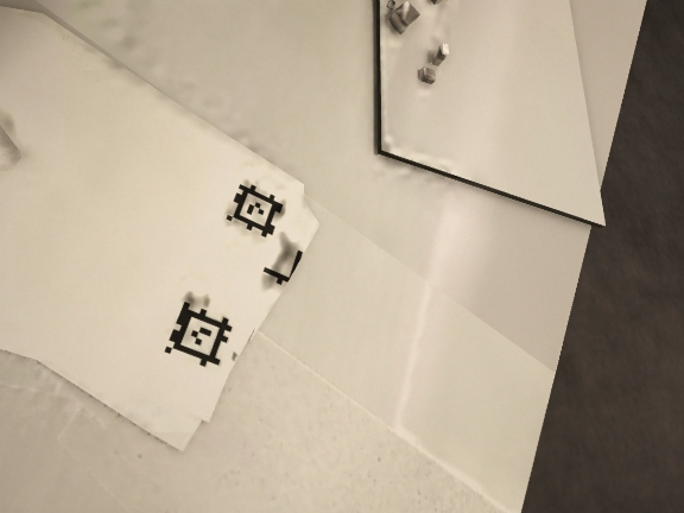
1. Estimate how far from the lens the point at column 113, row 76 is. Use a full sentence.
The point at column 113, row 76 lies at roughly 46.6 cm from the camera.
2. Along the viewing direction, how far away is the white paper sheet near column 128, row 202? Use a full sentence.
Measured from the camera, the white paper sheet near column 128, row 202 is 43.9 cm away.
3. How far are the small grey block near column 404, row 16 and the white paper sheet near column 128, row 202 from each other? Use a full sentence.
From the small grey block near column 404, row 16 to the white paper sheet near column 128, row 202 it is 34.8 cm.
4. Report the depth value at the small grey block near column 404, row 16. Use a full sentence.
The depth of the small grey block near column 404, row 16 is 60.9 cm.
